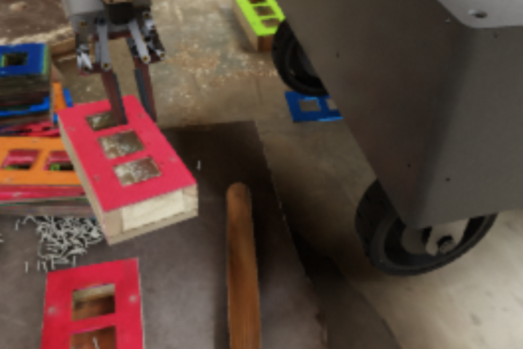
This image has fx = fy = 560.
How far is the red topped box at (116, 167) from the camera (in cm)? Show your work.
Physical span ≈ 8.7 cm
Edge pixels: (81, 183), (168, 144)
Span in pixels = √((168 - 81)² + (183 - 144)²) = 95 px
Distance = focal length × physical span / span in pixels = 560 × 8.7 / 95 = 51.3 cm
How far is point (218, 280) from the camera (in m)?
0.594
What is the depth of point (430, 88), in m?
0.408
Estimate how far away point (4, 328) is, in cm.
52.5
